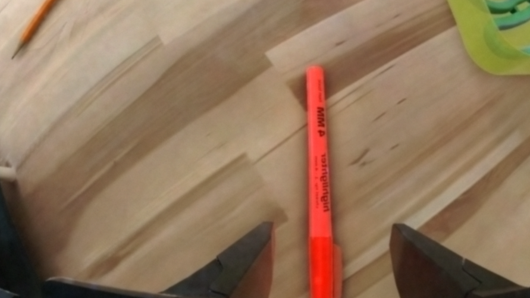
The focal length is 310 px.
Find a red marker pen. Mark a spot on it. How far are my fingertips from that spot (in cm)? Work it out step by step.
Where the fingertips would meet: at (332, 237), depth ~ 11.3 cm
Red marker pen: at (316, 144), depth ~ 15.7 cm
Forward = object depth - fingertip depth = 15.7 - 11.3 = 4.4 cm
Right of the fingertips ~ -0.4 cm
Down from the fingertips ~ -4.0 cm
Distance = sqrt(forward**2 + right**2 + down**2) = sqrt(4.4**2 + (-0.4)**2 + (-4.0)**2) = 6.0 cm
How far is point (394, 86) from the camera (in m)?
0.169
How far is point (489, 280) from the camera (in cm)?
6.3
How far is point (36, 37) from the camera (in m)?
0.173
